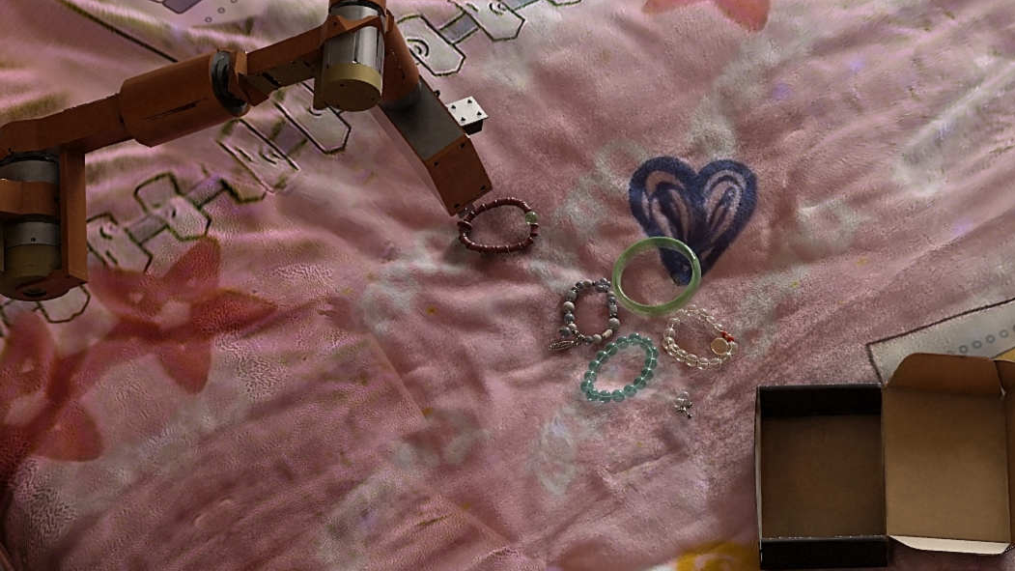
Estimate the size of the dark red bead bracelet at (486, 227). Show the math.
Real span ≈ 7.0 cm
Edges: (457, 230), (536, 222)
Span in the image = √((536 − 457)² + (230 − 222)²) = 79 px
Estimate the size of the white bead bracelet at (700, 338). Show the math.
Real span ≈ 4.7 cm
Edges: (680, 361), (716, 322)
Span in the image = √((716 − 680)² + (361 − 322)²) = 53 px
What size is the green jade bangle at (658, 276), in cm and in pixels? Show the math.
Real span ≈ 7.6 cm
Edges: (612, 276), (700, 276)
Span in the image = 700 − 612 = 88 px
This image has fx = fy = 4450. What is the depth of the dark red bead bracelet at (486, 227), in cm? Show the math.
Depth = focal length × real span / span in the image = 4450 × 7.0 / 79 = 394.3 cm
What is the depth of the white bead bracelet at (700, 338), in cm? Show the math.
Depth = focal length × real span / span in the image = 4450 × 4.7 / 53 = 394.6 cm
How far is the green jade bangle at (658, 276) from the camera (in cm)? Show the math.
Depth = focal length × real span / span in the image = 4450 × 7.6 / 88 = 384.3 cm
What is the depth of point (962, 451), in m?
3.60
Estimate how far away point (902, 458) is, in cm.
359.2
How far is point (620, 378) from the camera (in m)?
3.75
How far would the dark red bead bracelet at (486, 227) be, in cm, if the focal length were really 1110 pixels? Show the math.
Depth = focal length × real span / span in the image = 1110 × 7.0 / 79 = 98.4 cm
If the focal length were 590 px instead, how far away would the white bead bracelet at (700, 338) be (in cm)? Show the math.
Depth = focal length × real span / span in the image = 590 × 4.7 / 53 = 52.3 cm
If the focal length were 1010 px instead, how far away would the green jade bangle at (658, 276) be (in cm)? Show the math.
Depth = focal length × real span / span in the image = 1010 × 7.6 / 88 = 87.2 cm
